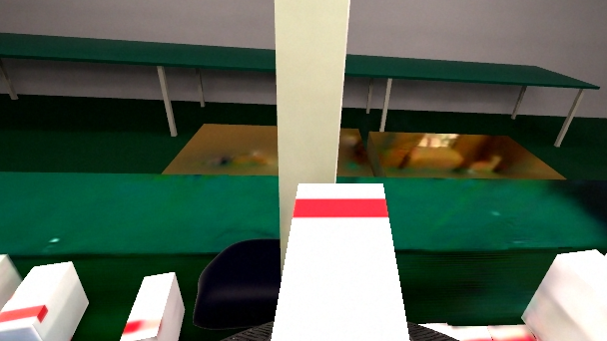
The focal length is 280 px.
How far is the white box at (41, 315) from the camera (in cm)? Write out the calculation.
Real span ≈ 14.5 cm
Opposite edges: (13, 294), (71, 337)
Span in the image = sqrt((71 - 13)^2 + (337 - 294)^2) = 72 px
Depth = focal length * real span / span in the image = 280 * 14.5 / 72 = 56.4 cm
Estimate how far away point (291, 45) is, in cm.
21.8
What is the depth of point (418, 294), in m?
0.729
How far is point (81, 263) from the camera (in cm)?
73.4
